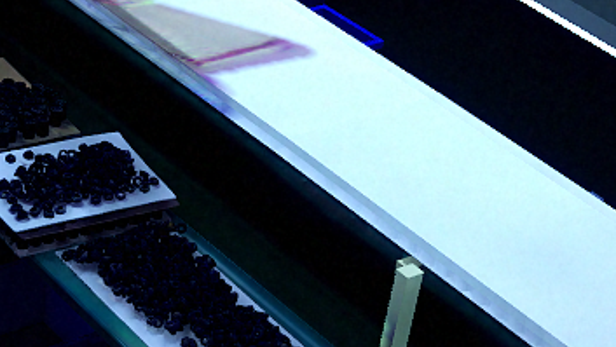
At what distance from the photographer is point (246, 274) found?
166.37 inches

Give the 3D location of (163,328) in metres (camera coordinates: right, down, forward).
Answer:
(-0.307, 0.329, 4.018)

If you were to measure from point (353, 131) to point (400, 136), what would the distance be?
104 millimetres

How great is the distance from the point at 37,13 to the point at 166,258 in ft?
4.408

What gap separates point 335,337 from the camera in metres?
4.091

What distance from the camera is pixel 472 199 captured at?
3.939 m

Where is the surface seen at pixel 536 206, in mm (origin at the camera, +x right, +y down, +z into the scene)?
(476, 69, 3949)

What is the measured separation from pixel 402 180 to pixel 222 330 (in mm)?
489

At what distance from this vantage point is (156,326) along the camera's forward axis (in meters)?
3.997

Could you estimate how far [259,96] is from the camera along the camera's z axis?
4.205 meters

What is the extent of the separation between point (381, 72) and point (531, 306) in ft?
3.066

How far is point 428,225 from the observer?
12.561 feet

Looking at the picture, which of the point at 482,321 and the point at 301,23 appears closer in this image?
the point at 482,321

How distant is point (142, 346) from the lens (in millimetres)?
3963

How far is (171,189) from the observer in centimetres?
452.5

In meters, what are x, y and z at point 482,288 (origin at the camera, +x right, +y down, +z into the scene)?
(0.338, 0.223, 3.678)

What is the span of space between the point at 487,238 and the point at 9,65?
1545 mm

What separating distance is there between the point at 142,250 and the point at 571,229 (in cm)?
97.2

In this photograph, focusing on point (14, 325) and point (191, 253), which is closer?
point (191, 253)

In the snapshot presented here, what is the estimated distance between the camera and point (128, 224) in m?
4.345

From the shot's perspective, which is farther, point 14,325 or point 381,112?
point 14,325
